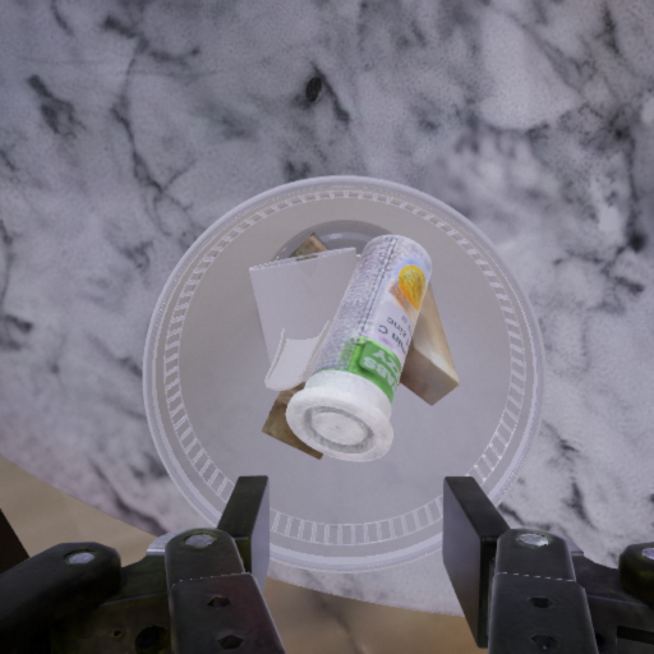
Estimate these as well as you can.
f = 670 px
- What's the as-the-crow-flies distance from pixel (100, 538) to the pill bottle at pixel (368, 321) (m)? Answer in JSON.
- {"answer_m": 1.100}
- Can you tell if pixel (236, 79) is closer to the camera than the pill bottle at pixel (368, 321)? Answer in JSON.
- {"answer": false}
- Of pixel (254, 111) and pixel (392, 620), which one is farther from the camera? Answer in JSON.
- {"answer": "pixel (392, 620)"}
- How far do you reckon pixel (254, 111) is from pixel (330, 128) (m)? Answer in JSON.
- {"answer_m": 0.036}
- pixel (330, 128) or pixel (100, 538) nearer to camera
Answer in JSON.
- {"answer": "pixel (330, 128)"}
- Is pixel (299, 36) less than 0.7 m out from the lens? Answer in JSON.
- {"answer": true}
